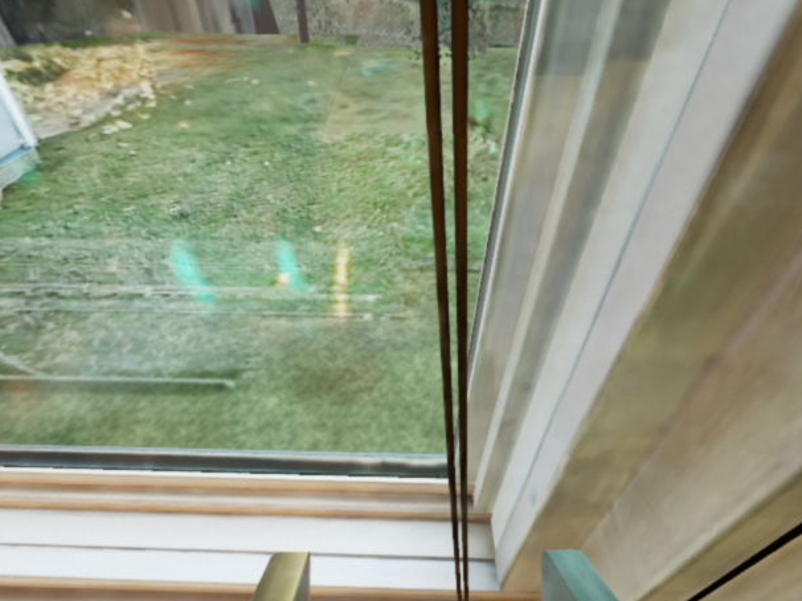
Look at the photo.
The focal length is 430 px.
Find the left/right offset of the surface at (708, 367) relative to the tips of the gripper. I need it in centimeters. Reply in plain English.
Probably 9.2 centimeters to the right.
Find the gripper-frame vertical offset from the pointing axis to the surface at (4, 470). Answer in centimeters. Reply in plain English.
Go 6.2 centimeters down.
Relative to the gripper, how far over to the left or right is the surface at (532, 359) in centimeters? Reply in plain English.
It comes to 5.9 centimeters to the right.
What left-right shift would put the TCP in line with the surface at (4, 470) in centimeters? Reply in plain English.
Just about 28.8 centimeters to the left.
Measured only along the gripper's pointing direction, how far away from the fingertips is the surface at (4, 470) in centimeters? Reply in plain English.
Estimated 23.1 centimeters.
